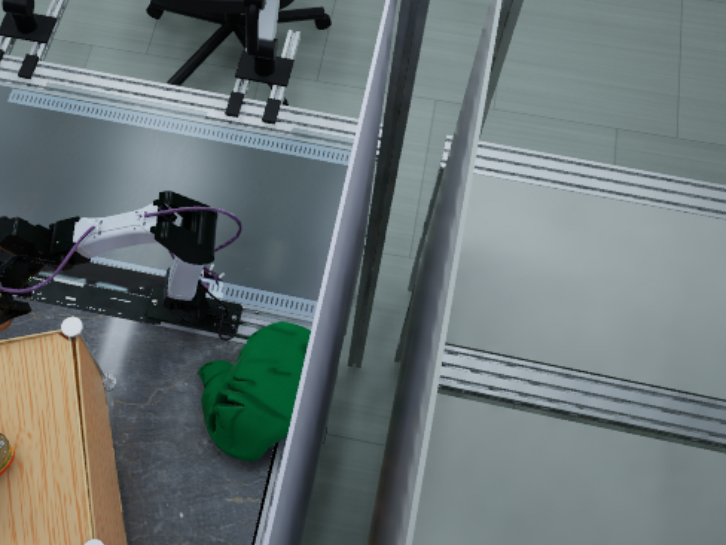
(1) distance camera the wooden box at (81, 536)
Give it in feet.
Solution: 4.9
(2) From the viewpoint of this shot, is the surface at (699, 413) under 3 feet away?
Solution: nope
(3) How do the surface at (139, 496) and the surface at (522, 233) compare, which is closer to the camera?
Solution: surface at (139, 496)
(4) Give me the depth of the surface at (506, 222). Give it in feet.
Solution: 7.0
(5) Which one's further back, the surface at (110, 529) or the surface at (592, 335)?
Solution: surface at (592, 335)
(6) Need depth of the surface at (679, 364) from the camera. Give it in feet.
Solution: 6.7
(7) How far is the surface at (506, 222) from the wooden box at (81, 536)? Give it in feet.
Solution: 3.8
